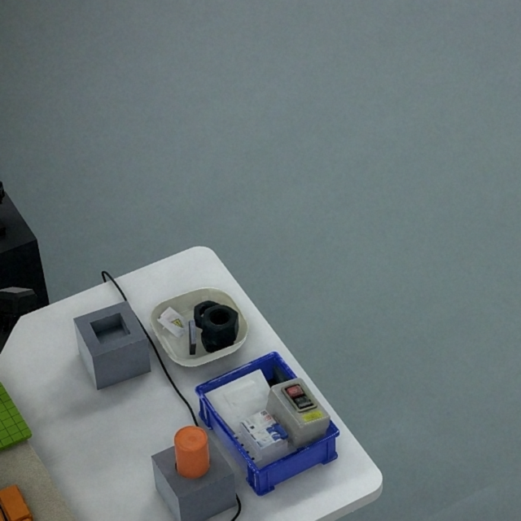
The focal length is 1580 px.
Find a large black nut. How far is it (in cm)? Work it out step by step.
Position in the image: (223, 322)
Edges: (219, 305), (221, 345)
Size in pixels = sqrt((221 - 219)**2 + (345 - 305)**2) = 40 px
Physical size ~ 6.5 cm
Depth = focal length * physical size / size in pixels = 1580 * 6.5 / 40 = 256.8 cm
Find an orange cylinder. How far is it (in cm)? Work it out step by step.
Position in the image: (192, 442)
Edges: (189, 425), (194, 477)
Size in pixels = sqrt((194 - 189)**2 + (477 - 425)**2) = 52 px
Physical size ~ 7.7 cm
Depth = focal length * physical size / size in pixels = 1580 * 7.7 / 52 = 234.0 cm
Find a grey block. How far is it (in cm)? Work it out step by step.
Position in the image: (111, 351)
Edges: (100, 309), (125, 380)
Size in pixels = sqrt((125 - 100)**2 + (380 - 309)**2) = 75 px
Physical size ~ 11.9 cm
Depth = focal length * physical size / size in pixels = 1580 * 11.9 / 75 = 250.7 cm
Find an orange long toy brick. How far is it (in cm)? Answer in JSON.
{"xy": [15, 508], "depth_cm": 224.7}
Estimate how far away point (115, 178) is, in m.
3.928
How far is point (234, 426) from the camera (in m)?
2.389
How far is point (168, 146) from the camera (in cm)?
401.9
